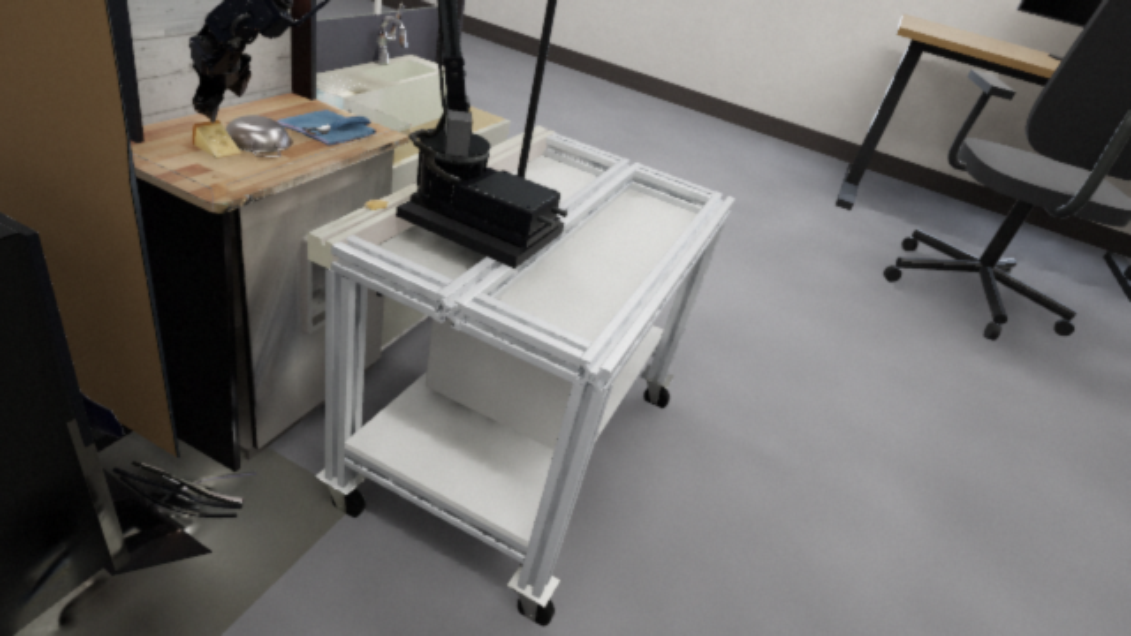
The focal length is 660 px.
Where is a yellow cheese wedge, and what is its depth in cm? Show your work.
Location: (212, 145)
Edges: (199, 121), (223, 157)
Apparent span = √((223 - 199)² + (157 - 121)²) = 43 px
Real span ≈ 5.9 cm
Depth = focal length · real span / apparent span = 660 · 5.9 / 43 = 90.6 cm
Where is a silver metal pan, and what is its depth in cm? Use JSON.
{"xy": [260, 128], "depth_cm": 95.5}
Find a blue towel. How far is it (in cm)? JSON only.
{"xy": [315, 121], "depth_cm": 107.2}
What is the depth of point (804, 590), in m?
1.154
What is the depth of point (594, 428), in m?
0.780
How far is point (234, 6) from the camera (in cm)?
75.1
